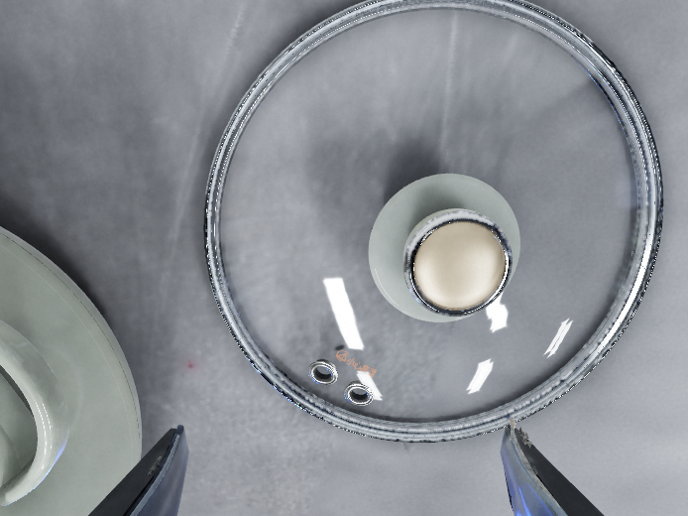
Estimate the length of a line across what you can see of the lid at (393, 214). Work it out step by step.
Actual span ≈ 23.3 cm
Endpoints: (203, 214), (662, 214)
Span in pixels = 662 - 203 = 459 px
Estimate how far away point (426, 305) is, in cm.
19.3
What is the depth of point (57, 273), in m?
0.223
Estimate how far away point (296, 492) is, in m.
0.294
